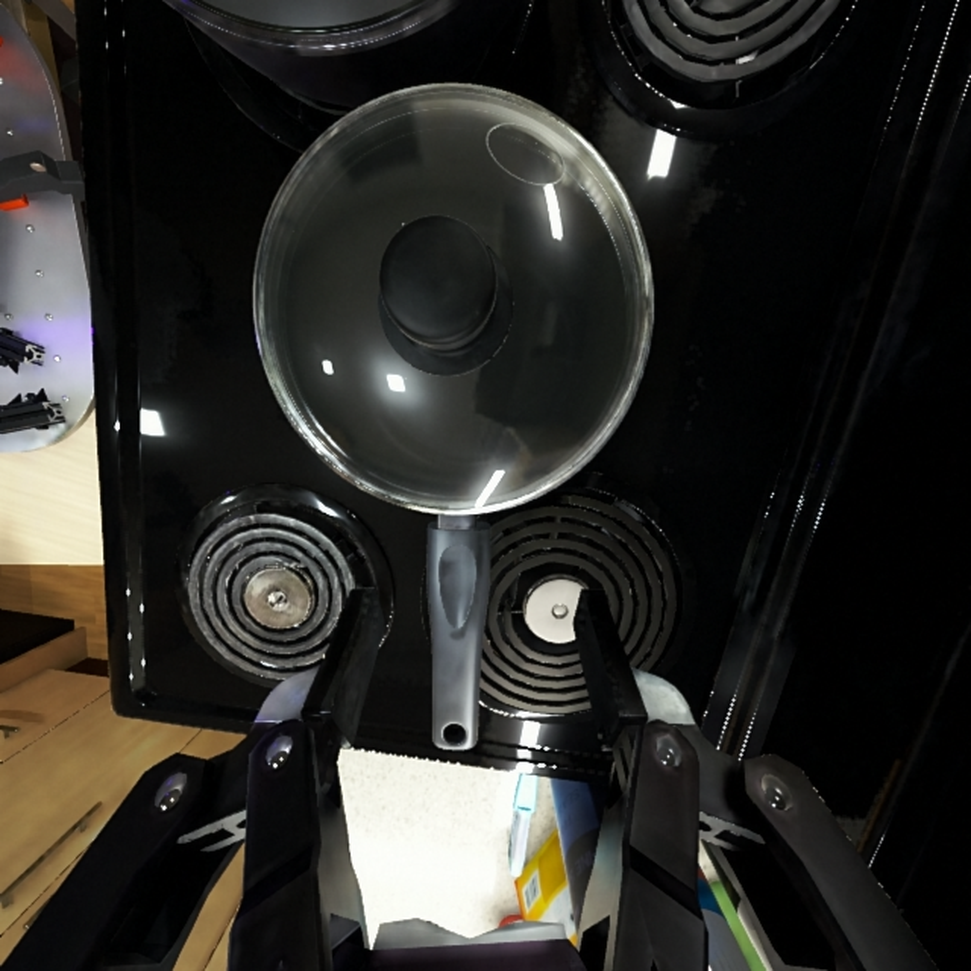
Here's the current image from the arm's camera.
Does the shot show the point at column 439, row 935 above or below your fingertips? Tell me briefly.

In the shot, the point at column 439, row 935 is below the fingertips.

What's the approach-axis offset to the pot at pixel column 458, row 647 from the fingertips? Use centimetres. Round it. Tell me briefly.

Roughly 2 centimeters ahead of the tips.

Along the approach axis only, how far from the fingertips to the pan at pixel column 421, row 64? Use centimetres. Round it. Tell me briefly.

Around 19 centimeters forward.

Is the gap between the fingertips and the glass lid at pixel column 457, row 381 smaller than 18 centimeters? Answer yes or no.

yes

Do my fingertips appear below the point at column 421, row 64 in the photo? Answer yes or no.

Yes.

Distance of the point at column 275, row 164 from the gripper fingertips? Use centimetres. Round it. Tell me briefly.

Looks like 32 centimeters.

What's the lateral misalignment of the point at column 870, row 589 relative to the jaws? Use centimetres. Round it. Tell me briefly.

About 26 centimeters right, I think.

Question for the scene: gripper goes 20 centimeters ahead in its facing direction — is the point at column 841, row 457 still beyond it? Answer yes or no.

no

